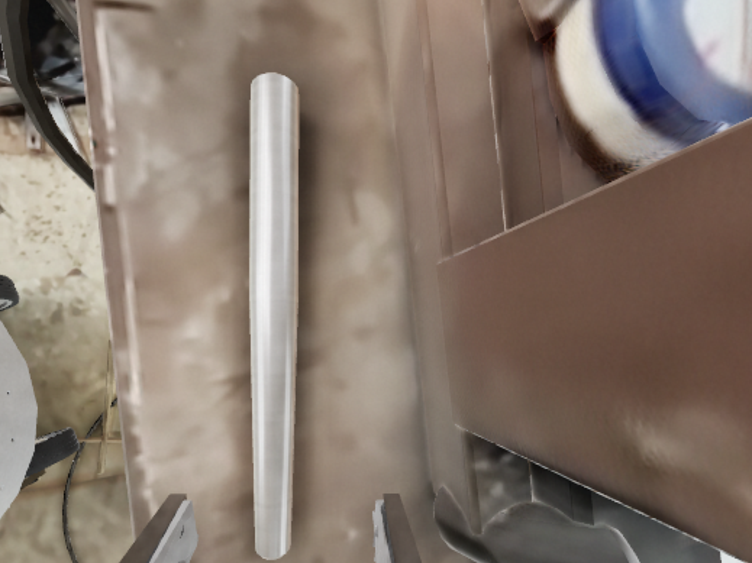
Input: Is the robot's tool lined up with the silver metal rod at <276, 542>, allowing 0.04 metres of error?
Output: yep
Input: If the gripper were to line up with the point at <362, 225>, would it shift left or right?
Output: I'd say right.
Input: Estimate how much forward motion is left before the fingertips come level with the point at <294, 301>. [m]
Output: About 0.030 metres.
